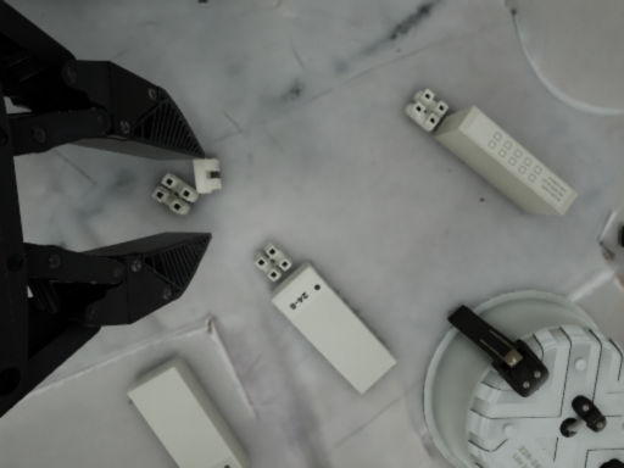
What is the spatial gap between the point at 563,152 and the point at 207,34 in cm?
27.1

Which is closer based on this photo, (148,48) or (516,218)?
(148,48)

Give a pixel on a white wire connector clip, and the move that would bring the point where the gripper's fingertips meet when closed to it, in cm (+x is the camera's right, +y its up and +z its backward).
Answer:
[205,168], offset (0.2, 2.0, -2.9)

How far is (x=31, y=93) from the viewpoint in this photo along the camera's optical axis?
10.7cm

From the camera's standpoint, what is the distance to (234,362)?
0.853ft

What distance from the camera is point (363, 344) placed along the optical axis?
0.251 m

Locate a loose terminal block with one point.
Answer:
(161, 194)

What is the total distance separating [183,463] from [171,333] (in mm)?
88

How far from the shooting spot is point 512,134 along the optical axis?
267 mm

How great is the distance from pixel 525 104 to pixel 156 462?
0.377 m

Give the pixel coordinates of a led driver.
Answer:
(306,313)

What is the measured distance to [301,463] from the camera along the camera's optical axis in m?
0.276

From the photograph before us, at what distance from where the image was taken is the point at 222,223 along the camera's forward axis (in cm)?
24.7

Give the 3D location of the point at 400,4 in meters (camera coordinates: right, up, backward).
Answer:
(0.060, 0.157, -0.245)

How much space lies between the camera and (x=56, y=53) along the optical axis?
10.4cm

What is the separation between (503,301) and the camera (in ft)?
0.915

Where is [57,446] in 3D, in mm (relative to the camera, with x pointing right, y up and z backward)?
(-177, -148, -251)

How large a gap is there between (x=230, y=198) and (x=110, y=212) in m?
0.079

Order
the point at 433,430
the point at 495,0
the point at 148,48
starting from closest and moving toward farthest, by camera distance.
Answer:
the point at 148,48
the point at 495,0
the point at 433,430

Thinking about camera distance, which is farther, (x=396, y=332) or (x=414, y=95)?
(x=396, y=332)
